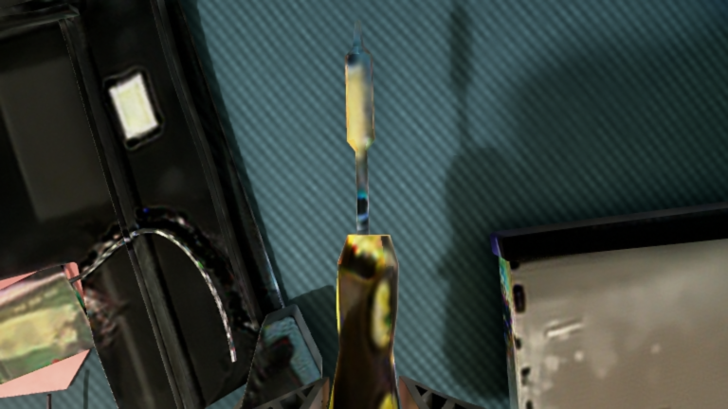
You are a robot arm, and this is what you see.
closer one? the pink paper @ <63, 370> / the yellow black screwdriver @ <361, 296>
the yellow black screwdriver
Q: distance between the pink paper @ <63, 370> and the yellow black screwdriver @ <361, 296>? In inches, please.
around 5.6in
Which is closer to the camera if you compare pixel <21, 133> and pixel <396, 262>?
pixel <396, 262>
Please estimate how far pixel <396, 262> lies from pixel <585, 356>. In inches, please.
around 3.6in
